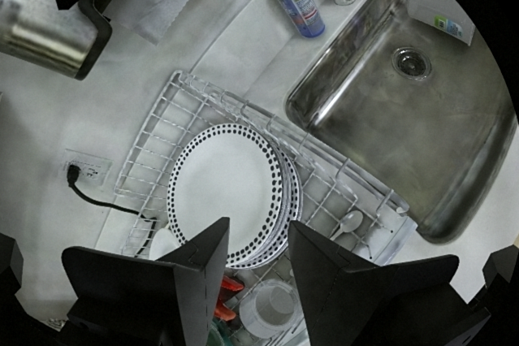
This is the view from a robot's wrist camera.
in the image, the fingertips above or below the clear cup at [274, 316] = above
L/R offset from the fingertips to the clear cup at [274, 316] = right: 5.3 cm
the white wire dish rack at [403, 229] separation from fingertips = 16.1 cm
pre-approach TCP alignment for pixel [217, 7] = left: 5.7 cm / up: 26.9 cm
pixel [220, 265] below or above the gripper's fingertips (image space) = below
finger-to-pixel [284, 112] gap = 37.9 cm
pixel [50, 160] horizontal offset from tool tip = left: 38.7 cm
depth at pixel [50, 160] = 33.8 cm
